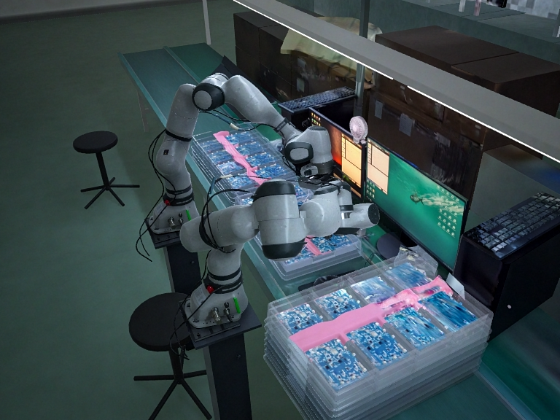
the pink foam strip at 359,319 depth value: 4.6 ft.
dist the spot at pixel 262,226 to the black keyboard at 499,241: 2.4 ft.
d(the spot at pixel 411,290, the pink foam strip at 359,319): 0.7 ft.
